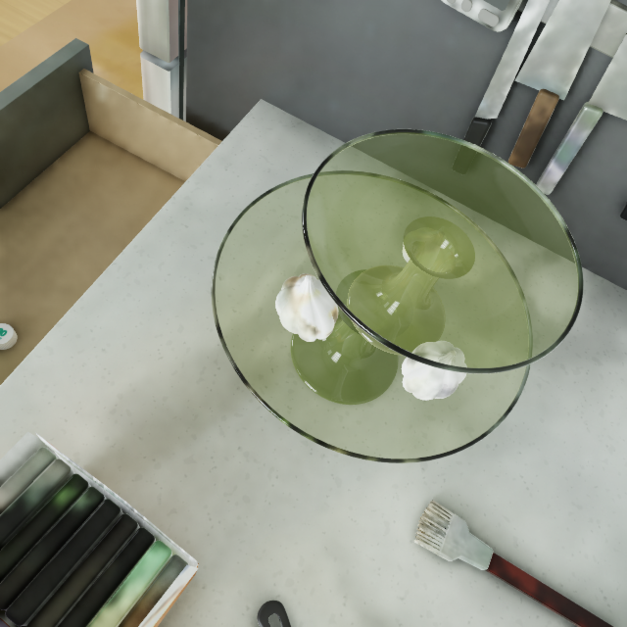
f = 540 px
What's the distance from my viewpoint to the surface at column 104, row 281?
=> 54.2 centimetres
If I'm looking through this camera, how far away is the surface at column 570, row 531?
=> 51.8 centimetres
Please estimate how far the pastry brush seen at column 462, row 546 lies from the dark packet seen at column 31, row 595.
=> 34.4 centimetres
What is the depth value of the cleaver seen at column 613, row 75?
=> 50.1 centimetres
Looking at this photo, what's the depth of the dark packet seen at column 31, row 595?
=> 31.0 centimetres
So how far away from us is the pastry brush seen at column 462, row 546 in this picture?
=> 48.0 centimetres
